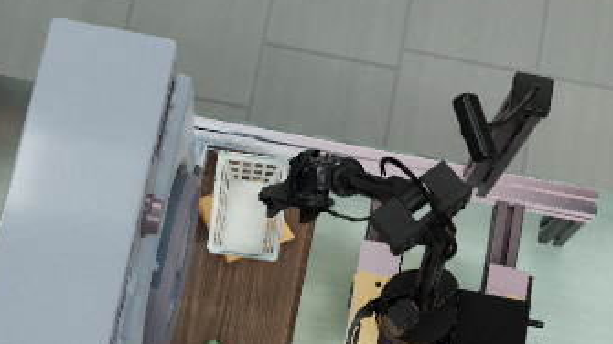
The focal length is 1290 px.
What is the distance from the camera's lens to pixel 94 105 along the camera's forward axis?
139.7 cm

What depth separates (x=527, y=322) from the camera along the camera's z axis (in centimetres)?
169.0

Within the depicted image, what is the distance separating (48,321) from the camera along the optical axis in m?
1.322

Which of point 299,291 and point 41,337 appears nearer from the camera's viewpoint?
point 41,337

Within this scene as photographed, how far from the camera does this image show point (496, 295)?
1700 millimetres

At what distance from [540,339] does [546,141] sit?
0.961 meters

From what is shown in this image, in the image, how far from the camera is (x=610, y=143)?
2.875 metres

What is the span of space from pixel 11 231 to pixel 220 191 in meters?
0.561

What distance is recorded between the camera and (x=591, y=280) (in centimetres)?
200.9

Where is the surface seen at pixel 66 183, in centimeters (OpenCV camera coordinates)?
(-25.5, 1.2, 136.8)

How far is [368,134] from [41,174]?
1535mm

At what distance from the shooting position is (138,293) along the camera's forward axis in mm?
1436

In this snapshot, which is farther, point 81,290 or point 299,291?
point 299,291

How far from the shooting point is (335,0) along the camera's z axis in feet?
9.631

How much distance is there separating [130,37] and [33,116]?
0.138 m

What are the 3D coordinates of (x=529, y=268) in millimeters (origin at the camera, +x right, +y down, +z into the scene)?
(343, 148, 2009)

